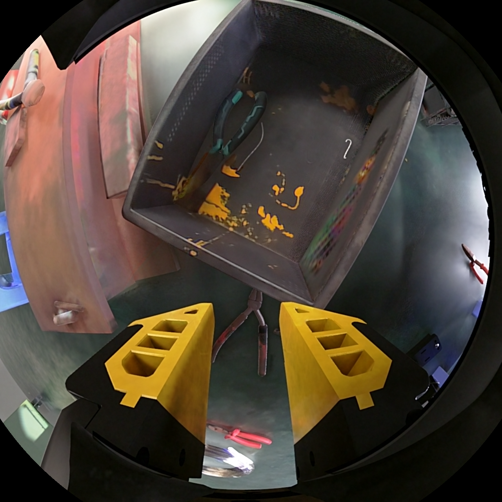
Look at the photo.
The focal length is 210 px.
the rusty pinkish-brown bar at pixel (113, 154) forward offset from fingertips along the gripper's axis: 23.4 centimetres
gripper centering move for the rusty pinkish-brown bar at pixel (113, 154): 21.1 centimetres left, 8.4 centimetres up
required lateral move for the point at (228, 178): left
TCP correction for the point at (273, 65): 4.5 centimetres right, 21.7 centimetres up
